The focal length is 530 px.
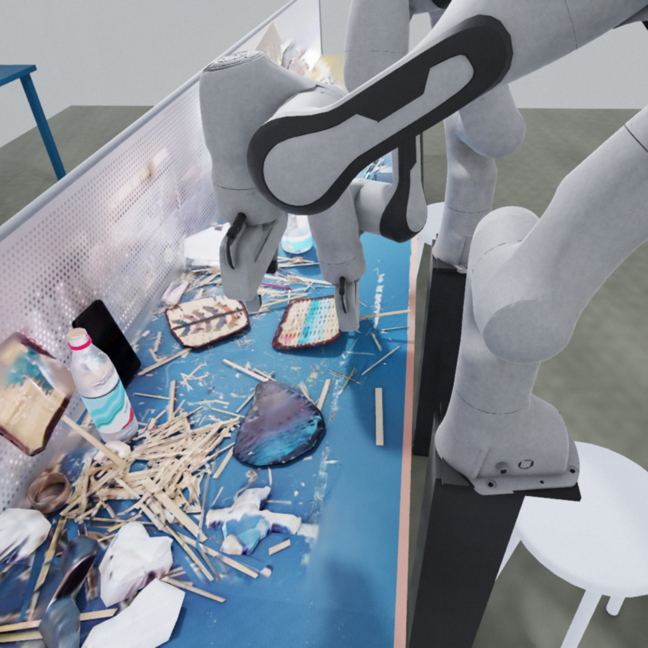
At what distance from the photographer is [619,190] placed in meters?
0.53

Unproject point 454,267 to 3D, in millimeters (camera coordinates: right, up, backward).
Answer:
(318, 138, -1278)

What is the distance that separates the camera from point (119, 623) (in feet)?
2.18

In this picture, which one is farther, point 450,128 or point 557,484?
point 450,128

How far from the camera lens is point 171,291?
1.24 metres

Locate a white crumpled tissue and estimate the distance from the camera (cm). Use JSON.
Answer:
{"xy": [127, 568], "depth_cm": 71.2}

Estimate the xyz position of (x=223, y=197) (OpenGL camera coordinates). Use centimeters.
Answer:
(-11.8, 14.9, -61.8)

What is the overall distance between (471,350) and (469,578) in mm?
545

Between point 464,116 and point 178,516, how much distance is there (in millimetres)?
909

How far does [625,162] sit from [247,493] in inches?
25.79

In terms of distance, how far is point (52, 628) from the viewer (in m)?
0.66

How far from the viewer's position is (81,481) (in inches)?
33.34

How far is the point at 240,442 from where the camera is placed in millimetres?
891

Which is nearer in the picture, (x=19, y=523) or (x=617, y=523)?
(x=19, y=523)

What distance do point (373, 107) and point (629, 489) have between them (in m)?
1.06

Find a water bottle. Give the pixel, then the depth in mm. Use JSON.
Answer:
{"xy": [97, 367], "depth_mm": 806}

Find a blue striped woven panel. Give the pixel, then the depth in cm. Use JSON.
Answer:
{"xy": [313, 316], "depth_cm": 113.1}

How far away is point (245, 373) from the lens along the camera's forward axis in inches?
40.46

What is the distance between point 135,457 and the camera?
2.874 feet

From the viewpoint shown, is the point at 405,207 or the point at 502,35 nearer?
the point at 502,35
